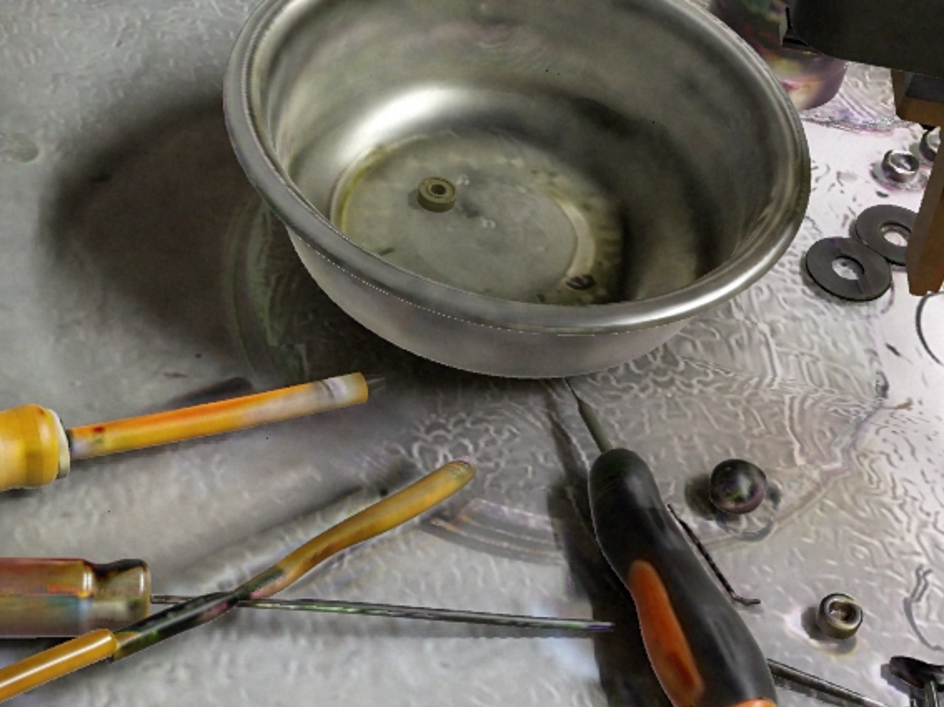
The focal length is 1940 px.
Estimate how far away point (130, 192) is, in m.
0.482
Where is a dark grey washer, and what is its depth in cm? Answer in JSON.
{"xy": [876, 213], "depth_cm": 53.8}
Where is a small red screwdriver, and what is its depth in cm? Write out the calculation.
Location: (52, 598)
Opposite edges: (19, 557), (19, 637)
Apparent size = 637 - 557 = 80 px
Actual size ~ 1.6 cm
Depth = focal length * actual size / apparent size = 1940 * 1.6 / 80 = 38.8 cm
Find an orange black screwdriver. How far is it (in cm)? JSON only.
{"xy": [646, 538], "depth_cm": 43.0}
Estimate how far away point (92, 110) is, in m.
0.498
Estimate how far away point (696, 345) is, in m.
0.492
